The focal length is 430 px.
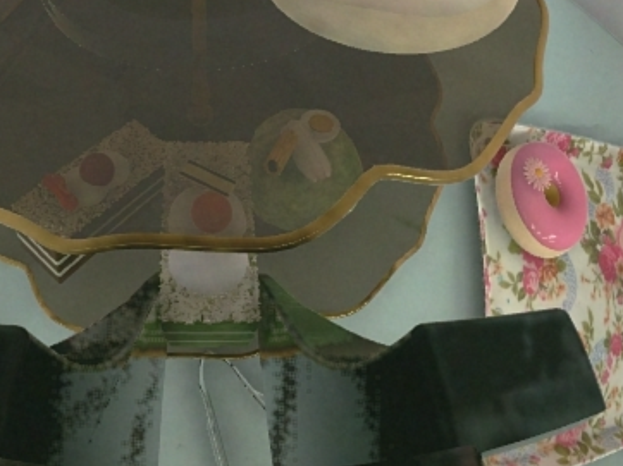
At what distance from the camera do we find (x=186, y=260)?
11.6 centimetres

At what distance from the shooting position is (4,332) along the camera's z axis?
2.8 cm

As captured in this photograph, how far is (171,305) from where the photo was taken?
0.112m

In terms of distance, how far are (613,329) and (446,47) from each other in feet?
0.902

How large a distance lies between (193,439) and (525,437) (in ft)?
0.617

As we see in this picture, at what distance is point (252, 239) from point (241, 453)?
16.6 centimetres

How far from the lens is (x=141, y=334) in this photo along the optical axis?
0.085 metres

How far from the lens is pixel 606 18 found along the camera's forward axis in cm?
33.4

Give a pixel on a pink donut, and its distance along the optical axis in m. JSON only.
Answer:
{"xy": [525, 193], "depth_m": 0.223}

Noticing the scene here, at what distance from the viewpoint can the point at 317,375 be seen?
6.8 centimetres

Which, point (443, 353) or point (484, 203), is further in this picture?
point (484, 203)

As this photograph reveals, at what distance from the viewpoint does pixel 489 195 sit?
24.7 centimetres

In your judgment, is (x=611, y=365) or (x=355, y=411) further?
(x=611, y=365)

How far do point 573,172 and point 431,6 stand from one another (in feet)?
0.706

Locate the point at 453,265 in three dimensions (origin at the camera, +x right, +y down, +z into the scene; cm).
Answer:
(8.1, 1.8, 23.5)

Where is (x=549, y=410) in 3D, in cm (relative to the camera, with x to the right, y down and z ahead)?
(2.3, 1.6, 3.3)

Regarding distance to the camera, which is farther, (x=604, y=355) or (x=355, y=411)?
(x=604, y=355)

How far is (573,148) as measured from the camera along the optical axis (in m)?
0.267
